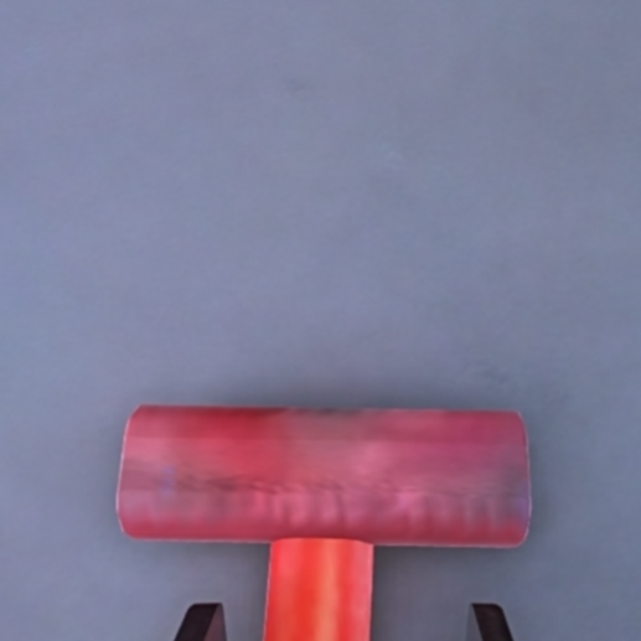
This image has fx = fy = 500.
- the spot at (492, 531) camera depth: 109mm.
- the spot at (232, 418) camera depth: 125mm.
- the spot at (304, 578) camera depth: 111mm.
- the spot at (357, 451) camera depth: 117mm.
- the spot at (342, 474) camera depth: 115mm.
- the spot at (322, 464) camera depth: 117mm.
